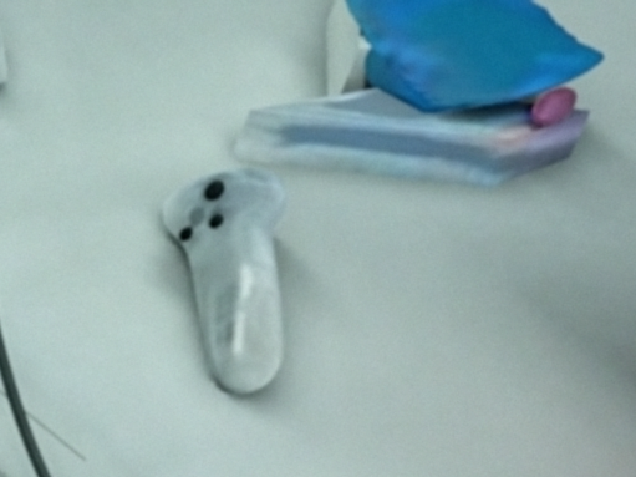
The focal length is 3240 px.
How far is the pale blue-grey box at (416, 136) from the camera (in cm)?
184.7
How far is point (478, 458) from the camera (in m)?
1.625
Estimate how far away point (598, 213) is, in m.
1.764
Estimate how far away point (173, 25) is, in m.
1.827
